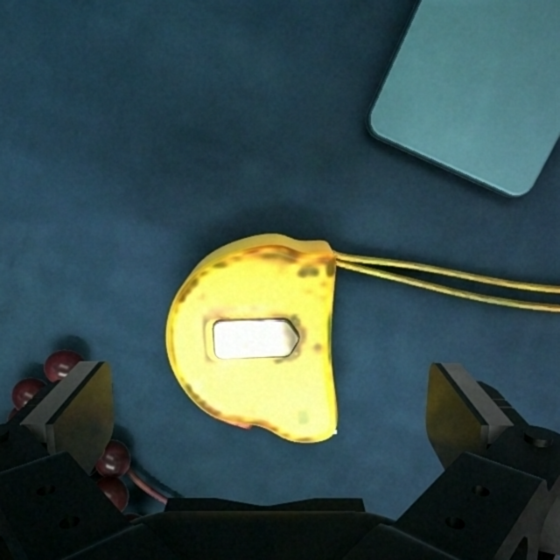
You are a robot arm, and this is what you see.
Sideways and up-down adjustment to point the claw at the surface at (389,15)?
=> Right 45 millimetres, up 115 millimetres.
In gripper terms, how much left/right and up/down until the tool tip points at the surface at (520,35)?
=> Right 92 millimetres, up 106 millimetres.
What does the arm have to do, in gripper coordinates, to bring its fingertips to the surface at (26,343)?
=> Left 107 millimetres, down 17 millimetres, forward 82 millimetres.
